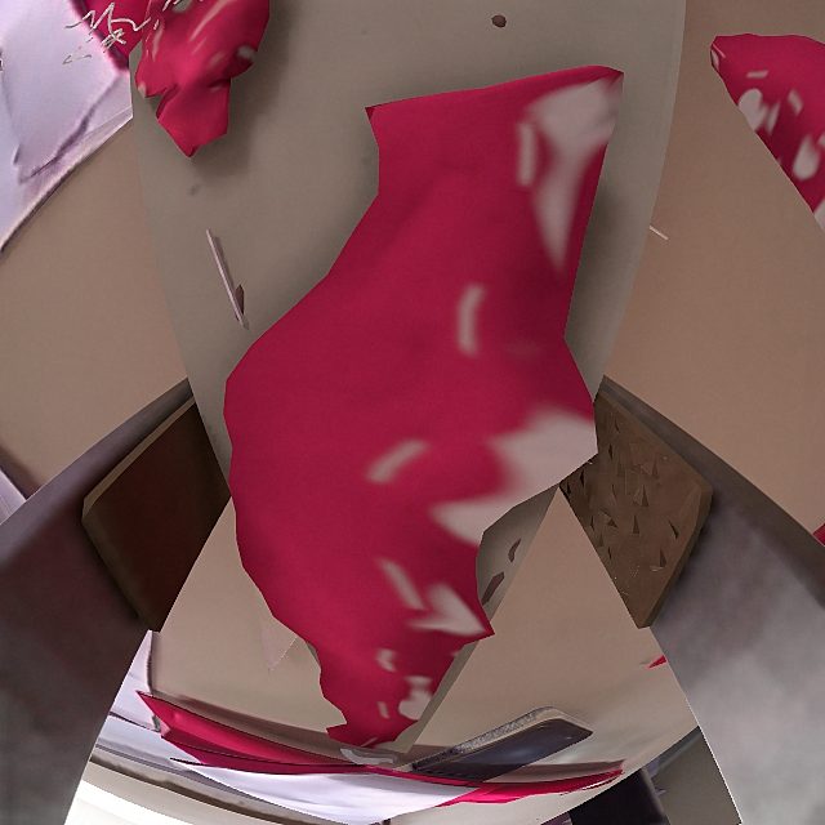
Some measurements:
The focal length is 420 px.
Prompt: In which lateral direction, left or right, does the black phone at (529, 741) sit relative to the gripper?
[A] right [B] left
Response: [A] right

Prompt: Forward gap along the gripper's pointing direction between gripper tips and the black phone?
[A] 2.9cm [B] 1.0cm [C] 1.7cm
Response: [A] 2.9cm

Prompt: wrist cam: the black phone above or below the jaws' center line, how far
[A] 25.5cm down [B] 25.5cm up
Response: [A] 25.5cm down

